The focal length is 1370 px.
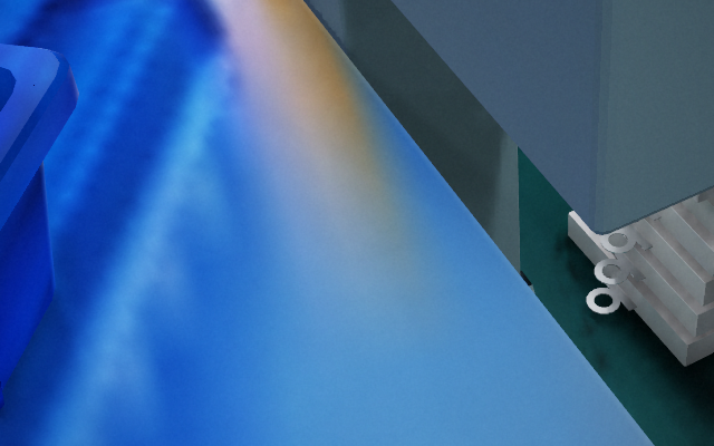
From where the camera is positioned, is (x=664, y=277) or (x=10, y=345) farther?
(x=664, y=277)

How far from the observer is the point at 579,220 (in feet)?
1.757

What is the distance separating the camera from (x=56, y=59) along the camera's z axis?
211mm

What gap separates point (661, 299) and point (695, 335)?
2.0cm

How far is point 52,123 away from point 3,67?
0.013 meters

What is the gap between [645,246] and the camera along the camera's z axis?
49.8 centimetres

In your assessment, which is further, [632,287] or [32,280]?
[632,287]

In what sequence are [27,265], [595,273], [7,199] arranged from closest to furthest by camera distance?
1. [7,199]
2. [27,265]
3. [595,273]

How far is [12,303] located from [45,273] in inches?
0.47

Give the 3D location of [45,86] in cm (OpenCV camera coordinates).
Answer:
(-4.7, -2.1, 20.6)

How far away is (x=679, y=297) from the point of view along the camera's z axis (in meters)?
0.487

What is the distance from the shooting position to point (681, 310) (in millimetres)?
490

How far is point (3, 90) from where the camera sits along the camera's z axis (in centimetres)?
21.3

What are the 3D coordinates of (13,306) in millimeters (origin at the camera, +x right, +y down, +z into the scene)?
(-55, 13, 220)

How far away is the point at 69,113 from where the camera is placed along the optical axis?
21.2 centimetres

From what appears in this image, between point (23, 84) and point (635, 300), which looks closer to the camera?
point (23, 84)

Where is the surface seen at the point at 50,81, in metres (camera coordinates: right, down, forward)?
(-0.046, -0.021, 0.207)

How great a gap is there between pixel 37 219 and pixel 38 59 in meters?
0.027

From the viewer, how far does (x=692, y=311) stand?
48.3 cm

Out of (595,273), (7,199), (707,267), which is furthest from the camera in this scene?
(595,273)

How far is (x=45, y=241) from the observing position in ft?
0.743
